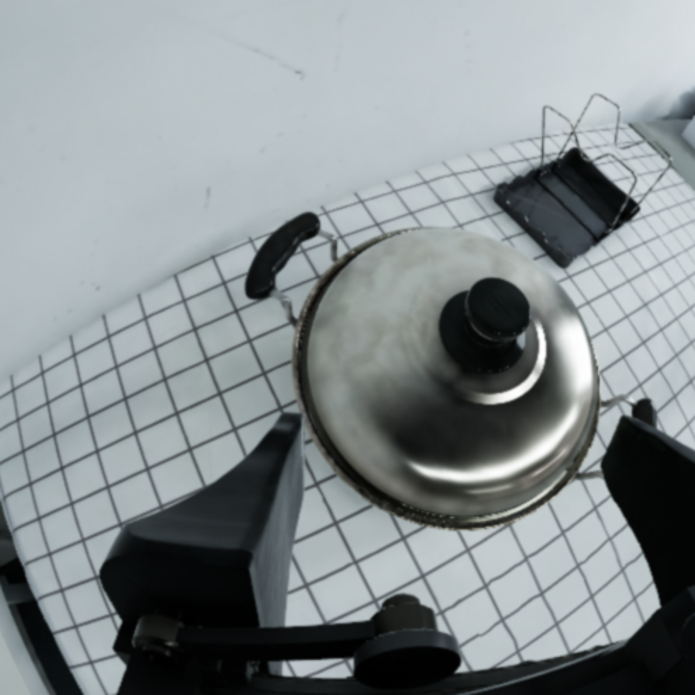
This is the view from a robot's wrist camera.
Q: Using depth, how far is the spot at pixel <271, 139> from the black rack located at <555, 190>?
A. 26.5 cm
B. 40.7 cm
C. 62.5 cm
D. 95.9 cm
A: B. 40.7 cm
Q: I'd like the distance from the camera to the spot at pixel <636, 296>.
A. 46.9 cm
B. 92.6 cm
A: A. 46.9 cm
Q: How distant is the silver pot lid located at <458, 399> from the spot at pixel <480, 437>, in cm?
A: 2.4 cm
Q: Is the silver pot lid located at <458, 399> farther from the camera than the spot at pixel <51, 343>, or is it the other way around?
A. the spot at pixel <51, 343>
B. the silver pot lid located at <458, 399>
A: A. the spot at pixel <51, 343>
